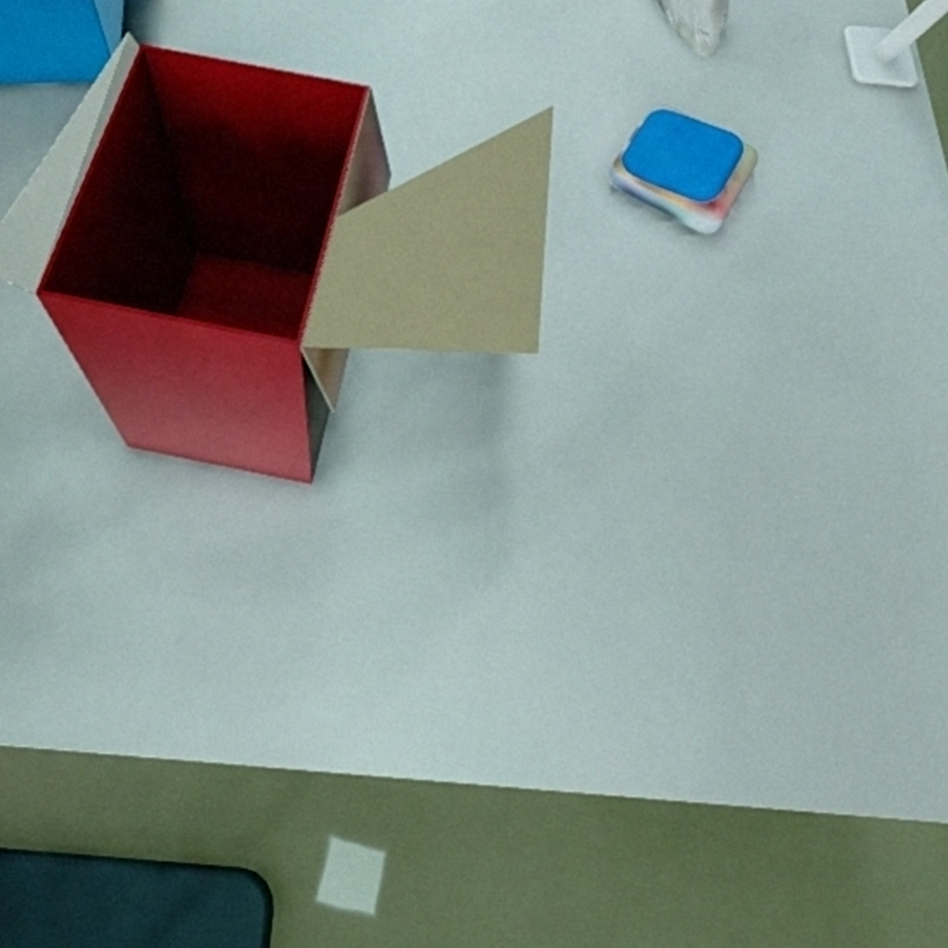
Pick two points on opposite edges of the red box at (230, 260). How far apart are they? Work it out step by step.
Real size ≈ 34.9 cm
Opposite edges: (1, 221), (540, 314)
Apparent size = √((540 − 1)² + (314 − 221)²) = 547 px
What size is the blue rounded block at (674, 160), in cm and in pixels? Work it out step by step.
Real size ≈ 11.9 cm
Opposite edges: (629, 137), (740, 194)
Apparent size = √((740 − 629)² + (194 − 137)²) = 125 px
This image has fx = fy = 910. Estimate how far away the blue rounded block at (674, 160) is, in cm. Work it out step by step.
Depth = focal length × real size / apparent size = 910 × 11.9 / 125 = 86.6 cm
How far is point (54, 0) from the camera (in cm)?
83.2
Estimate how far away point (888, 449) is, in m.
0.79
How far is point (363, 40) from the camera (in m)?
0.97
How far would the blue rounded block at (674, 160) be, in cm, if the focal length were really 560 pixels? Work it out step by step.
Depth = focal length × real size / apparent size = 560 × 11.9 / 125 = 53.3 cm
